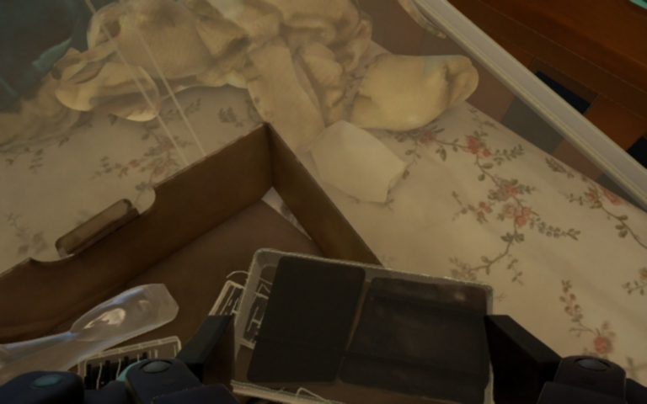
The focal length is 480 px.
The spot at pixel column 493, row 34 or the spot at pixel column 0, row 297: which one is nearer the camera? the spot at pixel column 0, row 297
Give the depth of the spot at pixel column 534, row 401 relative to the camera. 0.105 metres
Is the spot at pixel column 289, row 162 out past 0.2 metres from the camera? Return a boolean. true
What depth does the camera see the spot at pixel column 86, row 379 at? 0.360 metres
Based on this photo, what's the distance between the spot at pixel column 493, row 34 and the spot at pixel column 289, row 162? 0.247 metres
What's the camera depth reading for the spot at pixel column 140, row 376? 0.090 metres
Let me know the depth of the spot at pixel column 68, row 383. 0.088 metres
